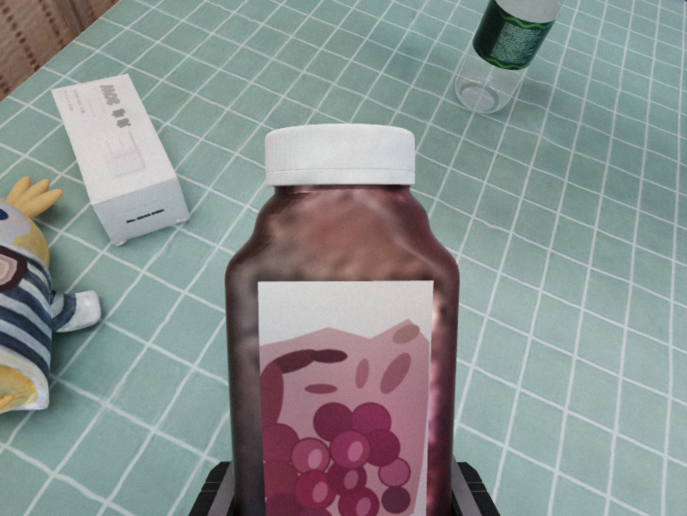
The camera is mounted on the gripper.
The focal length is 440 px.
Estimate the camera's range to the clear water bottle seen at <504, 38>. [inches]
16.3 in

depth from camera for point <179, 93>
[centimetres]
44.9 cm

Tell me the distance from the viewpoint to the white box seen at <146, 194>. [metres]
0.330 m

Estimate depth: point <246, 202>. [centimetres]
39.7 cm

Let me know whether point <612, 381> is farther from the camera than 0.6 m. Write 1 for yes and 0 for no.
0

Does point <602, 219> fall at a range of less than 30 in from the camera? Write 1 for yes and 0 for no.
1

